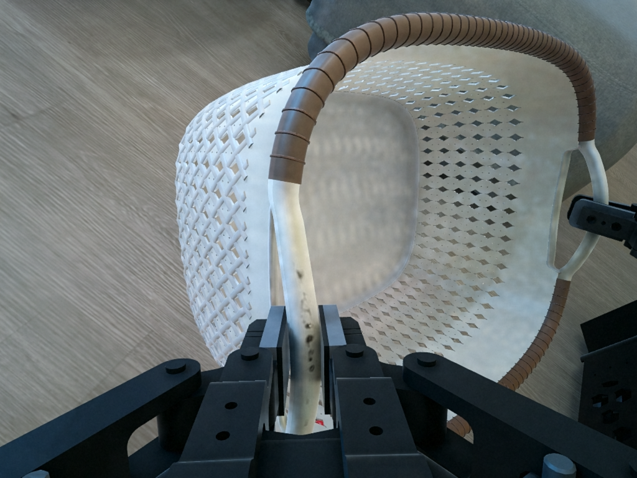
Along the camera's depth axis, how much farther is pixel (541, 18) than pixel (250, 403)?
0.523 m, approximately.

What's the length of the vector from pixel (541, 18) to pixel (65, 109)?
~0.681 m

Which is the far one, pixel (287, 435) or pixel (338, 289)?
Looks like pixel (338, 289).

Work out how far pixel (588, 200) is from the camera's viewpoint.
Pixel (588, 200) sits about 0.320 m away.

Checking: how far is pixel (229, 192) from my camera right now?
It's 0.187 m away.

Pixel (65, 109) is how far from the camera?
The depth is 0.570 m.

